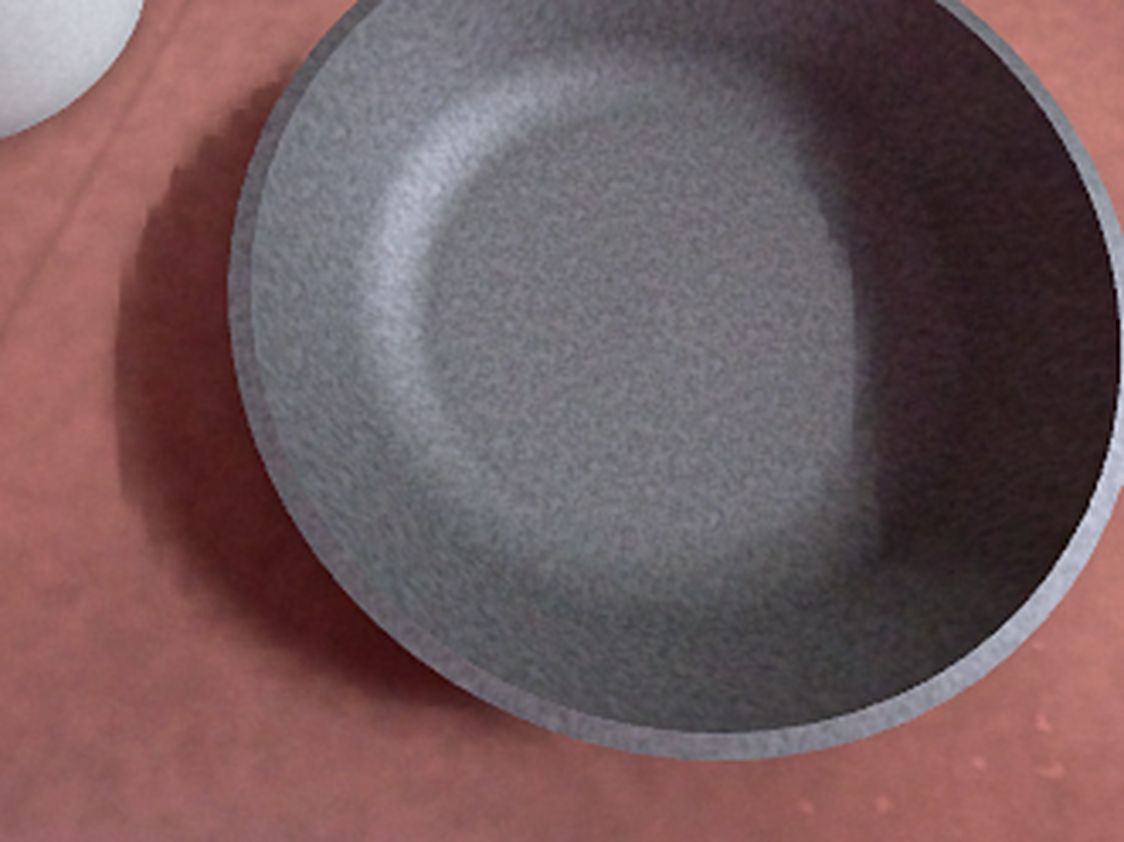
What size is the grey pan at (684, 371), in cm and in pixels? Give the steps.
Real size: about 31.1 cm
Edges: (358, 0), (1011, 653)
Size in the image = sqrt((1011 - 358)^2 + (653 - 0)^2) = 923 px
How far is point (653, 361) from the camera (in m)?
0.268
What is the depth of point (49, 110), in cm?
28.2
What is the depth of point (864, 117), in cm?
28.0
